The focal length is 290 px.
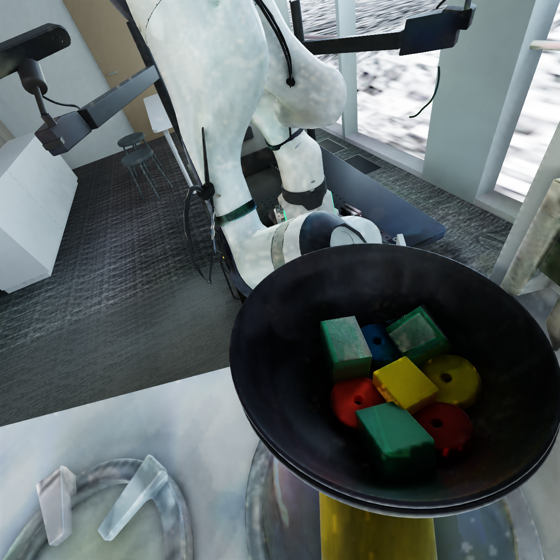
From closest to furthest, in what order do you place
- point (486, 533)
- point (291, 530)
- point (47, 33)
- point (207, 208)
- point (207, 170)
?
point (486, 533)
point (291, 530)
point (207, 170)
point (47, 33)
point (207, 208)

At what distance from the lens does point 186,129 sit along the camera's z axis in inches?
12.10

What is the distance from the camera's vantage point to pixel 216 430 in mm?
226

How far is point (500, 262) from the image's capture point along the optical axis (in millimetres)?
194

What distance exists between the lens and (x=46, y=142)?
484 mm

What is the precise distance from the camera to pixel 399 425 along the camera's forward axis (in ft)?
0.516

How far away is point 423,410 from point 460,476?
0.044 metres

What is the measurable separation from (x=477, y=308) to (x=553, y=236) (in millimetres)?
70

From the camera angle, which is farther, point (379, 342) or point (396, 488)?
point (379, 342)

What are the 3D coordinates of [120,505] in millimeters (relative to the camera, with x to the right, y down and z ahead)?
(-101, 143, 181)

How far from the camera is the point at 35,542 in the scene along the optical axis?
0.193 metres

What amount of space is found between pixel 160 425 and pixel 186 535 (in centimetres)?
8.3

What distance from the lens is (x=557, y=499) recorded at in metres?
0.161

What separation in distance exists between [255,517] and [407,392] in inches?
4.90

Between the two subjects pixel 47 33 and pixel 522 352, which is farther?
pixel 47 33

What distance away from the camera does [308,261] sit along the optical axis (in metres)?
0.233

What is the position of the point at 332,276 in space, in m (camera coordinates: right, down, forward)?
(0.045, -0.003, 0.243)

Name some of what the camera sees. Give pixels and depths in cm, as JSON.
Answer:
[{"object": "yellow block", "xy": [393, 383], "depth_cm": 18.1}, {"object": "green block", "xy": [336, 349], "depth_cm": 19.2}]
